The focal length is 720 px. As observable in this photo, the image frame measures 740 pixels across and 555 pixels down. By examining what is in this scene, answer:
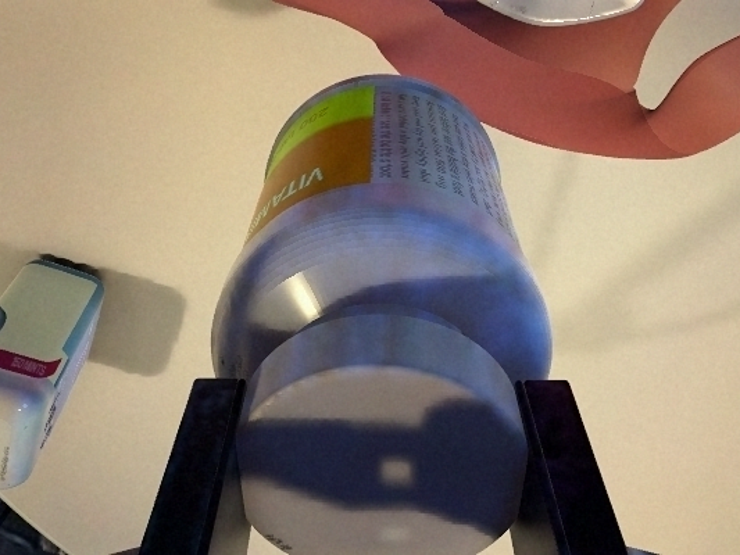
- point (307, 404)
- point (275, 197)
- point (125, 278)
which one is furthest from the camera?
point (125, 278)

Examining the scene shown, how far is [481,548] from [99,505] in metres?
0.42

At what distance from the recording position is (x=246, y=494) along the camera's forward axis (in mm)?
95

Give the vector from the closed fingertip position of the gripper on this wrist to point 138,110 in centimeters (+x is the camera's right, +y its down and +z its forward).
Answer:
(-10.1, -9.3, 20.3)

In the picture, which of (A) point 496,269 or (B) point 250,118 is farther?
(B) point 250,118

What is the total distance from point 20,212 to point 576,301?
0.898ft

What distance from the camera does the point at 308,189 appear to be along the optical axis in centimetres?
11.4

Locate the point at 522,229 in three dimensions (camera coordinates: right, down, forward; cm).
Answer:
(7.2, -2.3, 34.1)

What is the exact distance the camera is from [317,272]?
10.0 cm

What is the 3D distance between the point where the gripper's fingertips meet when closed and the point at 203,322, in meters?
0.28

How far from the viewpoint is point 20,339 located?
301 mm

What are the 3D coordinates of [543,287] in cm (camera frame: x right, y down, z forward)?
(8.6, 0.5, 36.0)

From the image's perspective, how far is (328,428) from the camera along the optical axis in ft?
0.29

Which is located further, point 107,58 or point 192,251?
point 192,251

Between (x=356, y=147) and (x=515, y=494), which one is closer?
(x=515, y=494)

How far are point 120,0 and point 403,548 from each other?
0.26 m

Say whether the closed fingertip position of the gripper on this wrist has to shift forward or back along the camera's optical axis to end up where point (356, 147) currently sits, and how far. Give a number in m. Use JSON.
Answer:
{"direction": "forward", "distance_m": 0.018}

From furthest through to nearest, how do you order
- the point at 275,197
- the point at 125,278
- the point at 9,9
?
1. the point at 125,278
2. the point at 9,9
3. the point at 275,197

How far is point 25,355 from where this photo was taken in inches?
11.63

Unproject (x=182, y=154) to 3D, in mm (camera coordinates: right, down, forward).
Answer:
(-84, -55, 320)

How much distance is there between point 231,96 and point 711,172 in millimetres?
215

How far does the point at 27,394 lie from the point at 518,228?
0.735 ft

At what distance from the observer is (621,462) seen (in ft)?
1.41

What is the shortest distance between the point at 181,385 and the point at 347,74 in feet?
0.65

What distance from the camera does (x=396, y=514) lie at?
96mm

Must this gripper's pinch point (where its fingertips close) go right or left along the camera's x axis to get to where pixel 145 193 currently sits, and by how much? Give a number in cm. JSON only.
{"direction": "left", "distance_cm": 10.5}

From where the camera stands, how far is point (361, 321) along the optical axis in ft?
0.30
